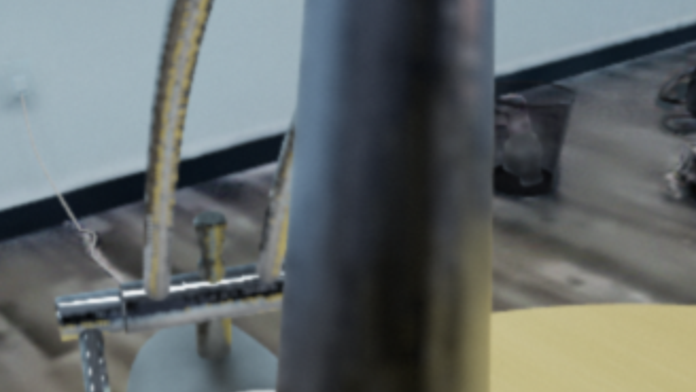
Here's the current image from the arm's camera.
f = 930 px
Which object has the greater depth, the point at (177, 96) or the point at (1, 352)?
The point at (1, 352)

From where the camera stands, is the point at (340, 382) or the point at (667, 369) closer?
The point at (340, 382)

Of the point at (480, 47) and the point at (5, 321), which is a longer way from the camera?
The point at (5, 321)

